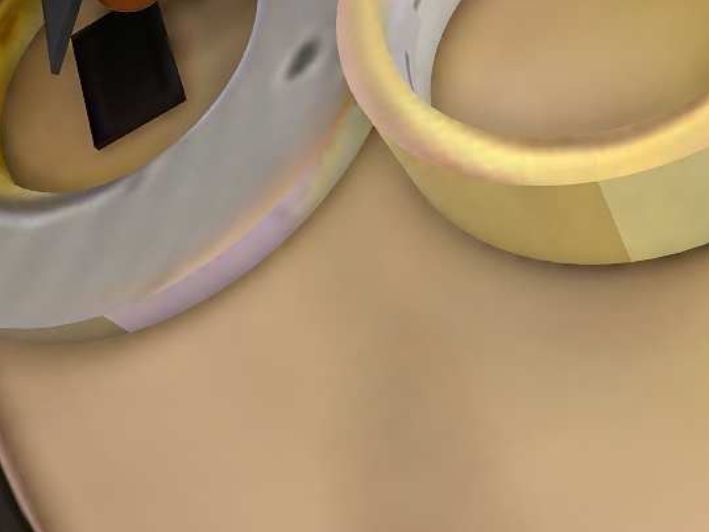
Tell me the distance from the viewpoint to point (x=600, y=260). Approximately 16.0 cm.
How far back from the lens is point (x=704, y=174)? Approximately 13.9 cm.
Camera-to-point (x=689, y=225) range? Approximately 15.0 cm.
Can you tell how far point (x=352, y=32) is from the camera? Approximately 17.3 cm.
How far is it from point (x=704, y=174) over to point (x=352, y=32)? Approximately 6.6 cm.
